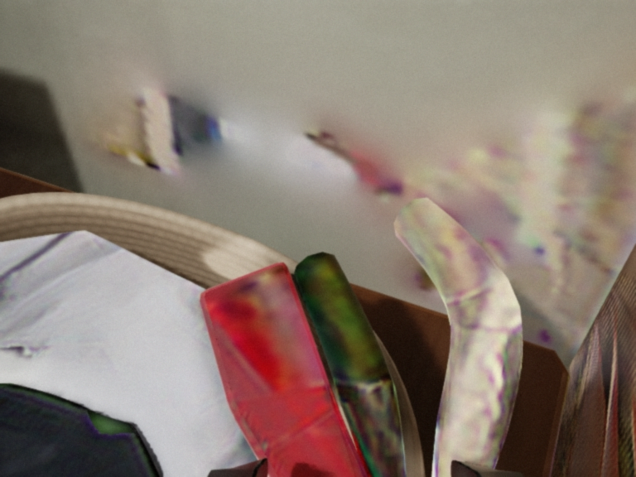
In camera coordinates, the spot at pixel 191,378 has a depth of 28.0cm.
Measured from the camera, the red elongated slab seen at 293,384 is 26.7cm away.
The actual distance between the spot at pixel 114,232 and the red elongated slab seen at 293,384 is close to 15.6cm.
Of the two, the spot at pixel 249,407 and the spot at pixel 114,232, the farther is the spot at pixel 114,232.
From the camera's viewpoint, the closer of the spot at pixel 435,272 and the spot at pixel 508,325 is the spot at pixel 508,325.
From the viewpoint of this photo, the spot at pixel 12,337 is 29.0cm away.
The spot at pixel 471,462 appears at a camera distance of 23.2cm.
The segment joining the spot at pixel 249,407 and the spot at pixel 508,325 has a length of 10.1cm.
